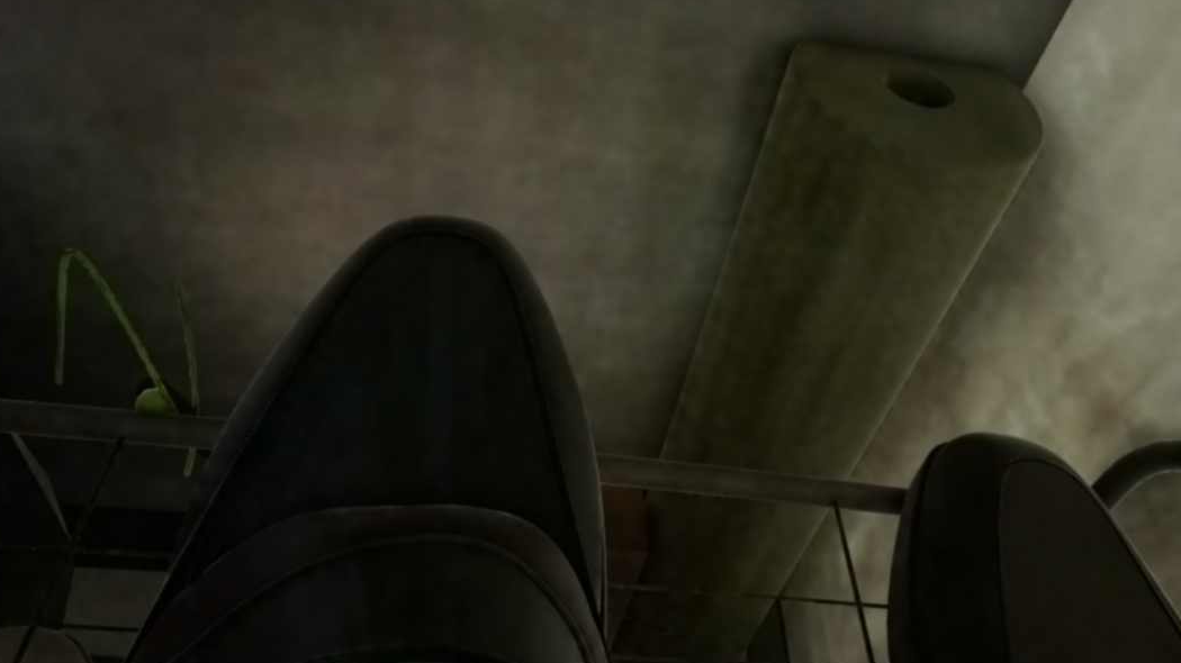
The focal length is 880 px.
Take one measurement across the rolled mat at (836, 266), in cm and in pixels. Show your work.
Physical size ≈ 13.3 cm
Endpoints: (733, 233), (950, 303)
Size in the image = sqrt((950 - 733)^2 + (303 - 233)^2) = 228 px
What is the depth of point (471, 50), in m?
0.49
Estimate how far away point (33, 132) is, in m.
0.51
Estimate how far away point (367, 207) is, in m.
0.56
